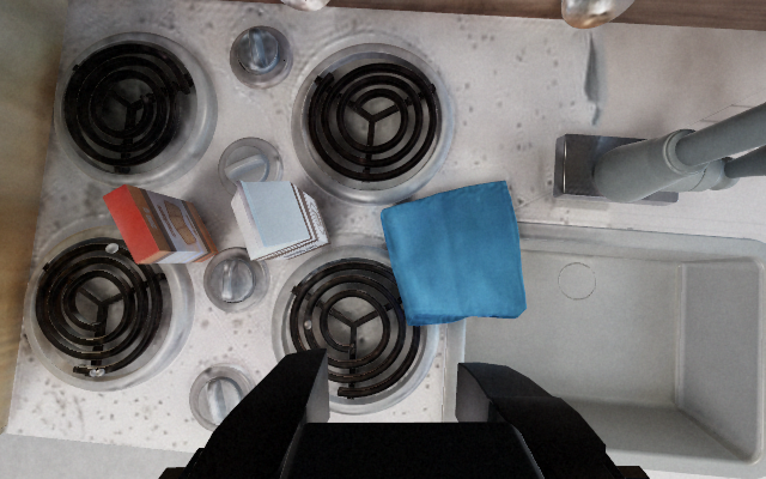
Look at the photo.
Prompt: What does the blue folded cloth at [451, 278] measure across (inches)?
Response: 4.1in

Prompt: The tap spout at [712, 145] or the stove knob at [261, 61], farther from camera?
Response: the stove knob

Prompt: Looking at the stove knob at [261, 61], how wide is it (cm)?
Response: 3.6cm

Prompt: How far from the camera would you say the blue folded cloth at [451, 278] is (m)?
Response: 0.258m

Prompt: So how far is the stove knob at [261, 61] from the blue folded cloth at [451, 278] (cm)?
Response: 23.1cm

